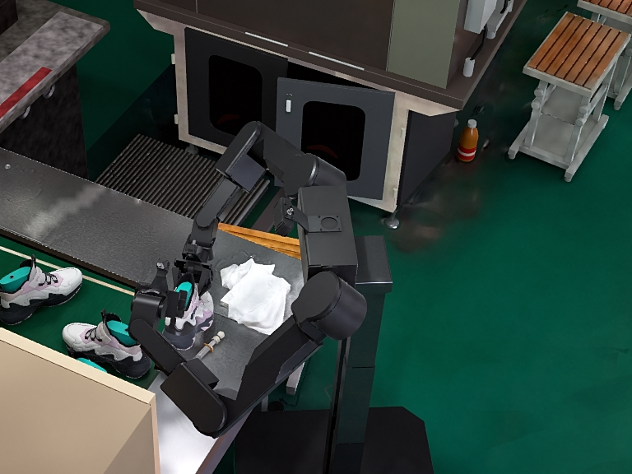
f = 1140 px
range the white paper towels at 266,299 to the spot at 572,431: 4.5 feet
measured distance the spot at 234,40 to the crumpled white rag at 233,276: 4.4 feet
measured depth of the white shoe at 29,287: 10.2 feet
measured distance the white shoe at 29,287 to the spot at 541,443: 6.0 feet
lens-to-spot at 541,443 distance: 12.8 feet
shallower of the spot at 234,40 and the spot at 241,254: The spot at 241,254
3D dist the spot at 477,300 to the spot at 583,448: 2.4 feet
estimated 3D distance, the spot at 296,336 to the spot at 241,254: 2.9 feet
